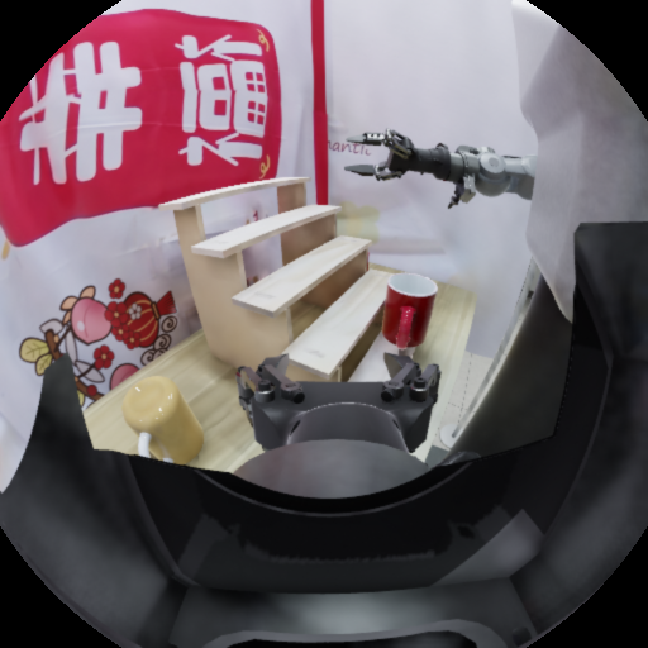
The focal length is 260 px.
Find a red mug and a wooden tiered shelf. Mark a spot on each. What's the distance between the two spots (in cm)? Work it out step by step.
Red mug: pixel (415, 315), depth ≈ 36.9 cm
Wooden tiered shelf: pixel (313, 279), depth ≈ 34.2 cm
Difference across the image ≈ 15.6 cm
Depth difference = 36.9 − 34.2 = 2.7 cm
Total distance = √(difference across the image² + depth difference²) = √(15.6² + 2.7²) = 15.8 cm
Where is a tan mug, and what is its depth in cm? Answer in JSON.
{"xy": [180, 437], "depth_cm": 26.5}
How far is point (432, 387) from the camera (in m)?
0.160
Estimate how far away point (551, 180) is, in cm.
14.2
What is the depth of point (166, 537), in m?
0.014
